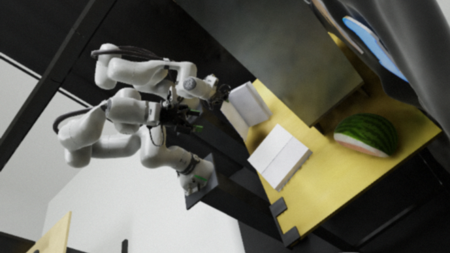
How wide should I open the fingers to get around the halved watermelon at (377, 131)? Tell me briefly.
Somewhere near 0.18 m.
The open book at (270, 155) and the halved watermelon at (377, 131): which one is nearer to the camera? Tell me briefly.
That would be the halved watermelon.
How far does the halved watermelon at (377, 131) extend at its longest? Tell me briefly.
Probably 0.27 m.
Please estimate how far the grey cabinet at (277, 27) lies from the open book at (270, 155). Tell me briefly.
I'd say 0.75 m.
